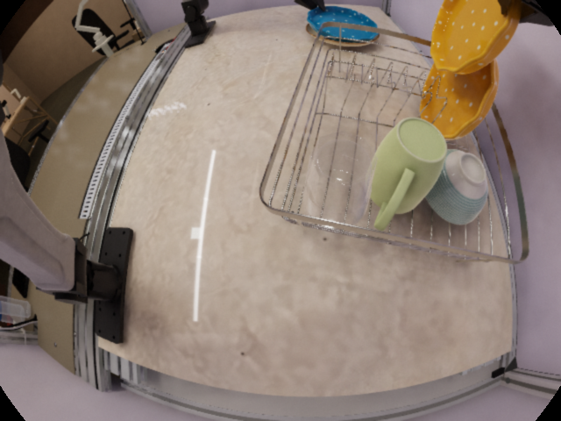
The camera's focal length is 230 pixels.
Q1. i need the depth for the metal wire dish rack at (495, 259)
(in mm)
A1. 150

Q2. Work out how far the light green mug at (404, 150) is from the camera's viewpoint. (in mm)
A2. 182

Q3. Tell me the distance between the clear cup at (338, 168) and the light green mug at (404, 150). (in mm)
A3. 66

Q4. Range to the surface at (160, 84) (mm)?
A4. 500

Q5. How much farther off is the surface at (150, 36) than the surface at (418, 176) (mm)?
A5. 527

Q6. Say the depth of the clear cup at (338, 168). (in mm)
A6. 195

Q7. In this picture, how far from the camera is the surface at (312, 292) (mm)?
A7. 270

